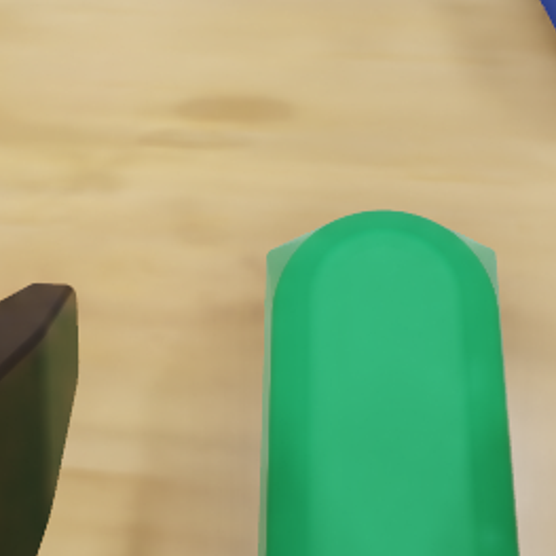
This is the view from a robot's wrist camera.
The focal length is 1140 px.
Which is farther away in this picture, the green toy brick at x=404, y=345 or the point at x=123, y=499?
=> The point at x=123, y=499.
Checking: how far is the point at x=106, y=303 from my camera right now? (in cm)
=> 18.0 cm.
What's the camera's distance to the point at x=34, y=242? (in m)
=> 0.185 m.
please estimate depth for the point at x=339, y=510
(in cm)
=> 12.5 cm.
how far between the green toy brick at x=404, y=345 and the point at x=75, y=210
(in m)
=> 0.075 m.
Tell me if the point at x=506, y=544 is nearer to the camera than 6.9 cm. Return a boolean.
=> False
